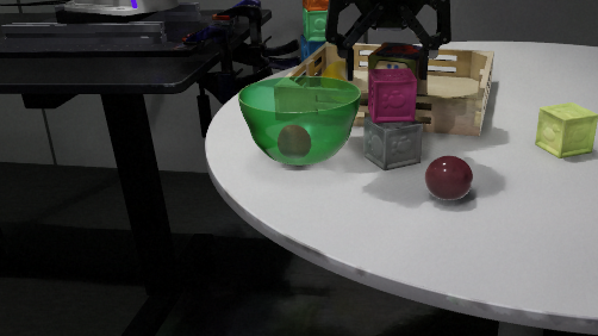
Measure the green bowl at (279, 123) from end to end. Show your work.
Physical size ~ 13.0 cm
Edge pixels: (245, 120), (353, 120)
Apparent size = 353 - 245 = 108 px
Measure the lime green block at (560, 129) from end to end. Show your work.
Physical size ~ 7.5 cm
Edge pixels: (537, 126), (595, 134)
Apparent size = sqrt((595 - 537)**2 + (134 - 126)**2) = 59 px
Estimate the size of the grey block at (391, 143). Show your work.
Physical size ~ 7.5 cm
Edge pixels: (363, 142), (421, 145)
Apparent size = sqrt((421 - 363)**2 + (145 - 142)**2) = 58 px
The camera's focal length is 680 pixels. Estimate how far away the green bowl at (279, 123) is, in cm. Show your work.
Depth = focal length * physical size / apparent size = 680 * 13.0 / 108 = 81.9 cm
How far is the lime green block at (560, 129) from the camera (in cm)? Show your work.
Depth = focal length * physical size / apparent size = 680 * 7.5 / 59 = 86.4 cm
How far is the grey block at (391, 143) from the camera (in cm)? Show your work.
Depth = focal length * physical size / apparent size = 680 * 7.5 / 58 = 87.9 cm
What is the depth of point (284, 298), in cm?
187.8
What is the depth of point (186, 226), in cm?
224.4
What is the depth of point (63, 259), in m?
2.06
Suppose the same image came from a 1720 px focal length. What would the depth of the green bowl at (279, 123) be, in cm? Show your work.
Depth = focal length * physical size / apparent size = 1720 * 13.0 / 108 = 207.0 cm
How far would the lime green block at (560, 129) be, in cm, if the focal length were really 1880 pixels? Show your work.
Depth = focal length * physical size / apparent size = 1880 * 7.5 / 59 = 239.0 cm
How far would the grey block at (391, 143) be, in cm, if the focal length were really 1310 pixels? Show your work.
Depth = focal length * physical size / apparent size = 1310 * 7.5 / 58 = 169.4 cm
